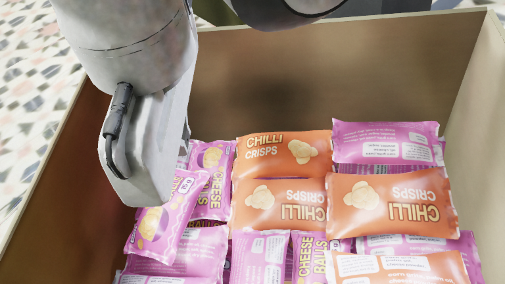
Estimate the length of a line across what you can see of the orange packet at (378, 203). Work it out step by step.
Actual size ≈ 14.2 cm
Opposite edges: (327, 204), (453, 203)
Apparent size = √((453 - 327)² + (204 - 203)²) = 126 px
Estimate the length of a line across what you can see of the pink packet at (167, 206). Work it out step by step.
Actual size ≈ 12.6 cm
Opposite edges: (147, 256), (184, 169)
Apparent size = √((184 - 147)² + (256 - 169)²) = 95 px
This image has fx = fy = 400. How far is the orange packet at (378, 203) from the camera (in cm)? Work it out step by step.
Depth = focal length × actual size / apparent size = 400 × 14.2 / 126 = 45.1 cm
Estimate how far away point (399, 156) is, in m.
0.487
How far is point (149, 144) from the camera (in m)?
0.281
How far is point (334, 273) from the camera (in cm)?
42.9
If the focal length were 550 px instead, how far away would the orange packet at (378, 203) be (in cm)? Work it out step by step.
Depth = focal length × actual size / apparent size = 550 × 14.2 / 126 = 62.0 cm
